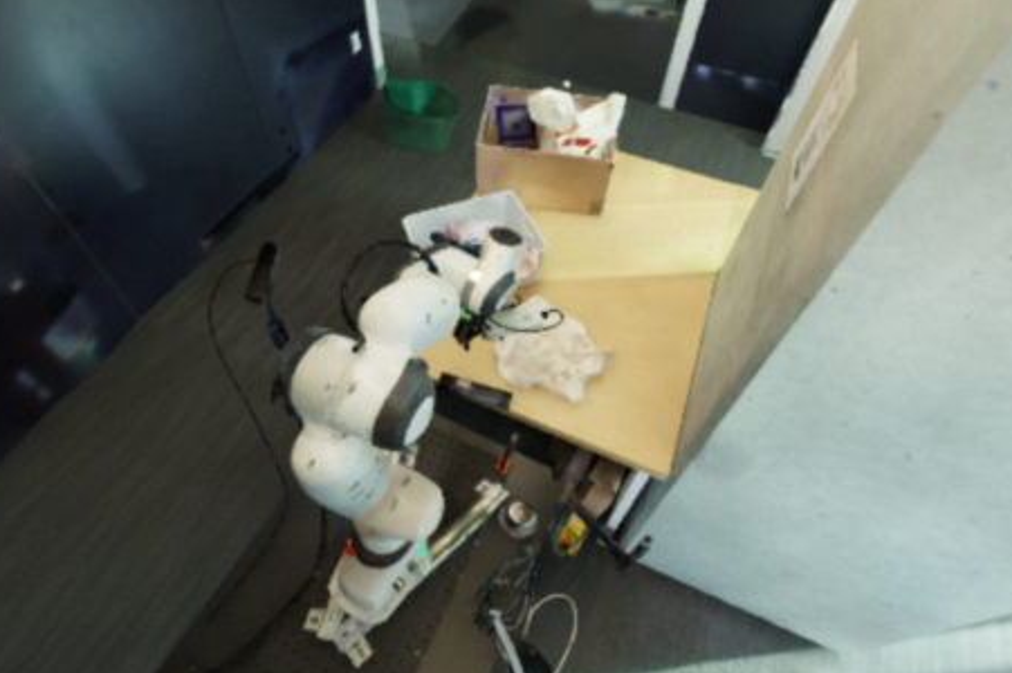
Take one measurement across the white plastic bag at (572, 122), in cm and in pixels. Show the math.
Physical size ≈ 27.6 cm
Opposite edges: (534, 119), (616, 127)
Size in the image = √((616 - 534)² + (127 - 119)²) = 82 px
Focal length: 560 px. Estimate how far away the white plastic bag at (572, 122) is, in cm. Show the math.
Depth = focal length · physical size / size in the image = 560 · 27.6 / 82 = 188.5 cm
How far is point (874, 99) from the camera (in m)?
0.832
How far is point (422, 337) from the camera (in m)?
0.761
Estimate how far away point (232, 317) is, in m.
2.555
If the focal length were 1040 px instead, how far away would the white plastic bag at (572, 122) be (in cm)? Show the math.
Depth = focal length · physical size / size in the image = 1040 · 27.6 / 82 = 350.0 cm
